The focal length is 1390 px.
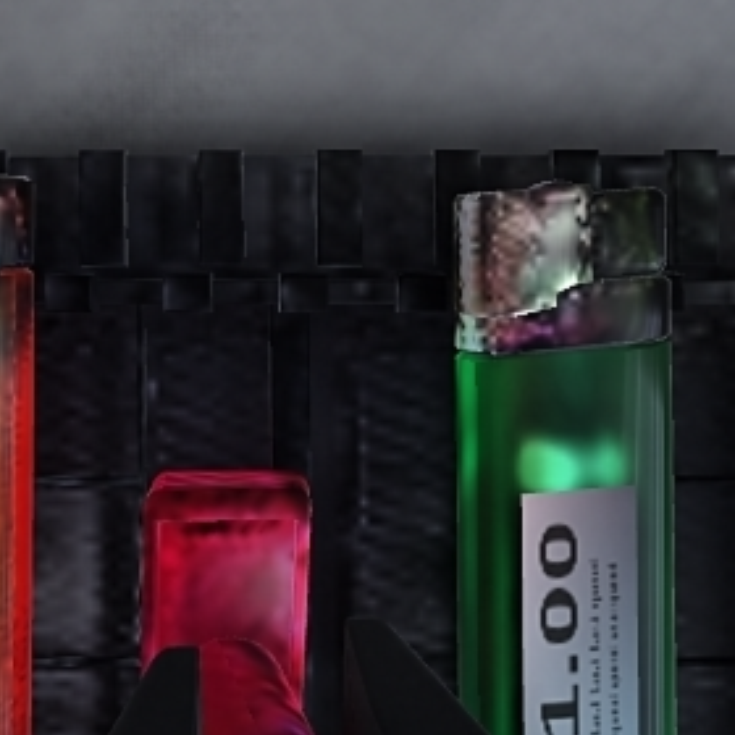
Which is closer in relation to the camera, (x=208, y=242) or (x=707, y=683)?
(x=208, y=242)

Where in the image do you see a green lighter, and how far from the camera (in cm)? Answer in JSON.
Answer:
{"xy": [555, 547], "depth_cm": 13.2}

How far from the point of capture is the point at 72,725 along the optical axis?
0.515 feet

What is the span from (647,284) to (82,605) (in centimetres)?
7.1

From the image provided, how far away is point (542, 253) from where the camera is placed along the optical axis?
13.0cm

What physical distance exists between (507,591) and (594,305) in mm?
28

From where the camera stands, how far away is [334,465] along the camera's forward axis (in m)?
0.157

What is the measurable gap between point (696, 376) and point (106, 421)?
66 millimetres

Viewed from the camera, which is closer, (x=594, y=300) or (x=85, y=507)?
(x=594, y=300)

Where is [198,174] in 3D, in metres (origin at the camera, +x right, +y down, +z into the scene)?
(-0.017, -0.020, 0.142)

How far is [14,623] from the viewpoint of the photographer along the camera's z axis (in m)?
0.131

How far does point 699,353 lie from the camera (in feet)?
0.526

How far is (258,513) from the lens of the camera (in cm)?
12.3

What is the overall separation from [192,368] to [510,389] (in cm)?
4.0

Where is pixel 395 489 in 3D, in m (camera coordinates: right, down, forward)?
(0.003, 0.013, 0.158)

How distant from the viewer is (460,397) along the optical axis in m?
0.135

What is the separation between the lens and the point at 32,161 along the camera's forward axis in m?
0.142
